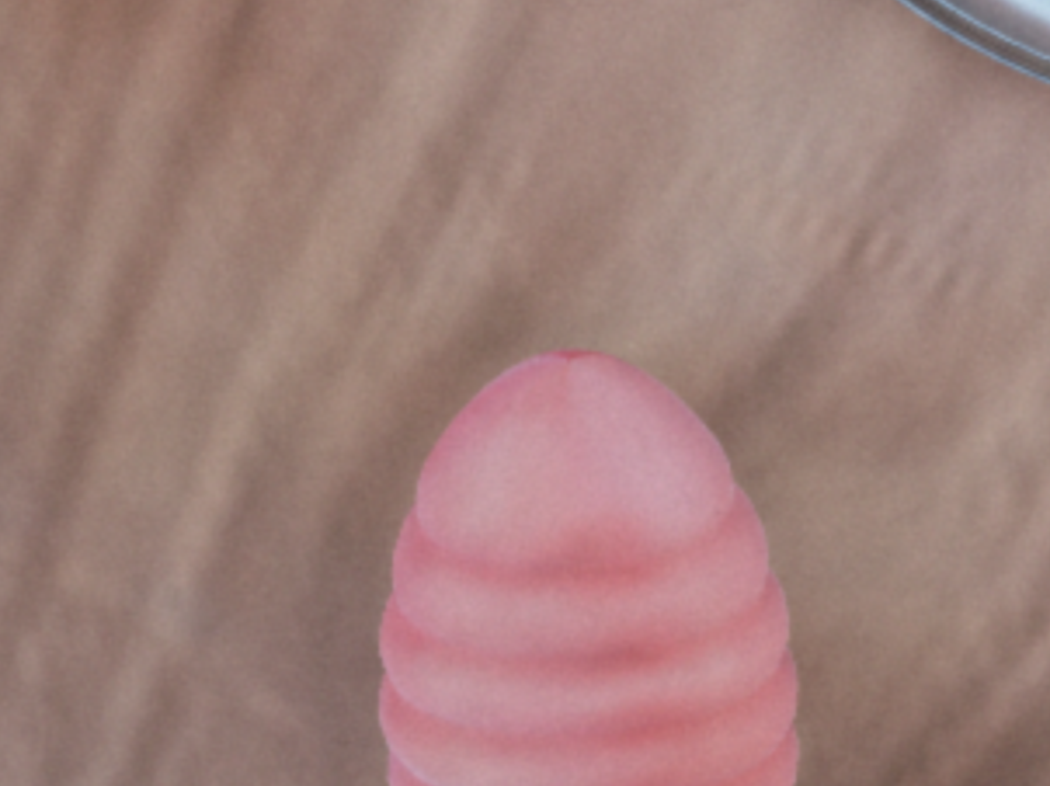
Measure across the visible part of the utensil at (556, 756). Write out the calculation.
Real size: about 2.2 cm
Edge pixels: (389, 756), (796, 756)
Size in the image = 796 - 389 = 407 px
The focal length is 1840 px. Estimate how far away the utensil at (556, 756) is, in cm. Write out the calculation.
Distance = focal length * real size / size in the image = 1840 * 2.2 / 407 = 9.9 cm
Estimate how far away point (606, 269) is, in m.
0.135
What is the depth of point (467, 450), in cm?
9.1
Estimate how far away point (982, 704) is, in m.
0.160
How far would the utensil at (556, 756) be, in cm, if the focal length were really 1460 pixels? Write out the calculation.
Distance = focal length * real size / size in the image = 1460 * 2.2 / 407 = 7.9 cm
